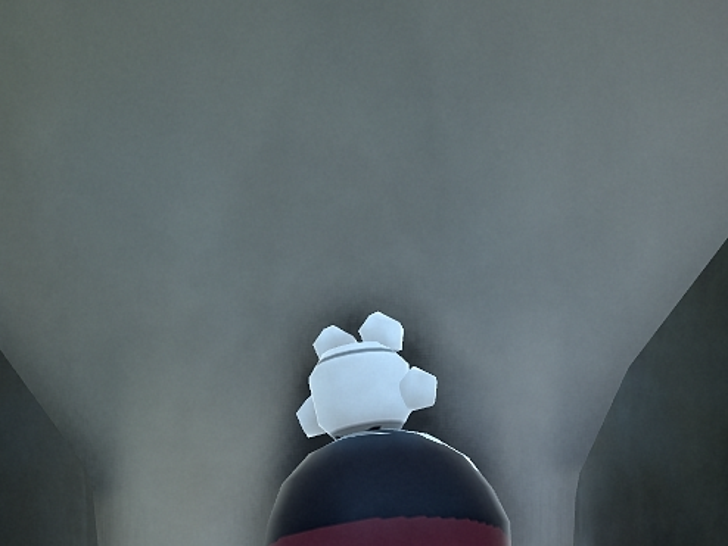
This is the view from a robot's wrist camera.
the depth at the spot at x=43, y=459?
0.079 metres

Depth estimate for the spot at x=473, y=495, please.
0.090 metres

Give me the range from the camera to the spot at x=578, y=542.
0.091 metres

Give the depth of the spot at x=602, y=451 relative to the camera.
0.080 metres

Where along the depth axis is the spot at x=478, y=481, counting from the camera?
0.092 metres

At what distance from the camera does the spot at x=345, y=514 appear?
0.087 metres

